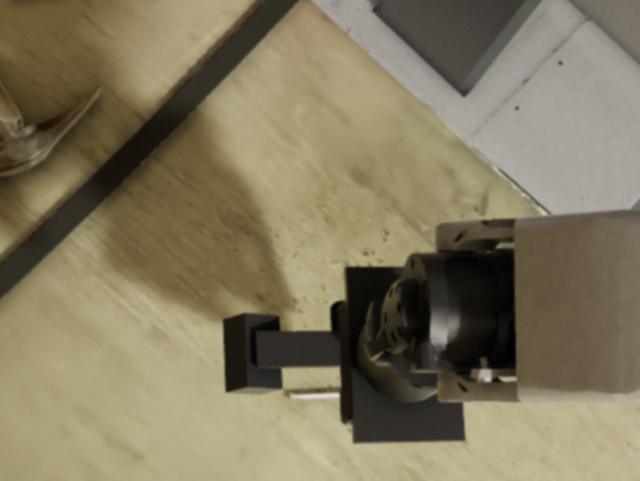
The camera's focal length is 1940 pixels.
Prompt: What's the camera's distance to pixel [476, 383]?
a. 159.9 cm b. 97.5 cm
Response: b. 97.5 cm

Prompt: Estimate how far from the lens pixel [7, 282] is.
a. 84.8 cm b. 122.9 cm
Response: b. 122.9 cm

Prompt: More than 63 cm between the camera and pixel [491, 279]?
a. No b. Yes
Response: b. Yes

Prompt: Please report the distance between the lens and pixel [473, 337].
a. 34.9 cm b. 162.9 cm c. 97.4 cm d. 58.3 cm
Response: c. 97.4 cm

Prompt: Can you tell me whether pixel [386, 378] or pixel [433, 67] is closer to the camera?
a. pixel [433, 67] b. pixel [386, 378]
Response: b. pixel [386, 378]

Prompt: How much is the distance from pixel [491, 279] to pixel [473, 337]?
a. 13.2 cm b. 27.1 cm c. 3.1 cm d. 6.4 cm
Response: c. 3.1 cm

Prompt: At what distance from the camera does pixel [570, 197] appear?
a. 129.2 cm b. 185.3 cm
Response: b. 185.3 cm

